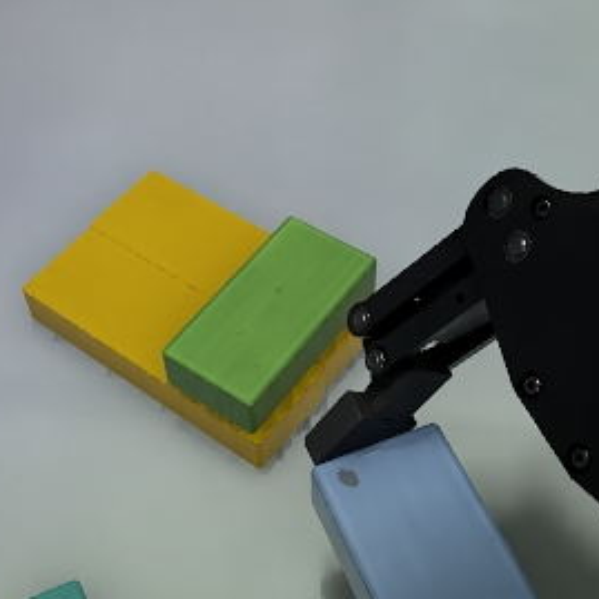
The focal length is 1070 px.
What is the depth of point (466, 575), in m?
0.214
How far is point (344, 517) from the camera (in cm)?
22.3
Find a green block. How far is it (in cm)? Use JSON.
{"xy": [219, 370], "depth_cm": 28.0}
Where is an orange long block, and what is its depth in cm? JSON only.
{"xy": [99, 310], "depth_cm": 31.3}
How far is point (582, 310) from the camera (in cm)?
18.4
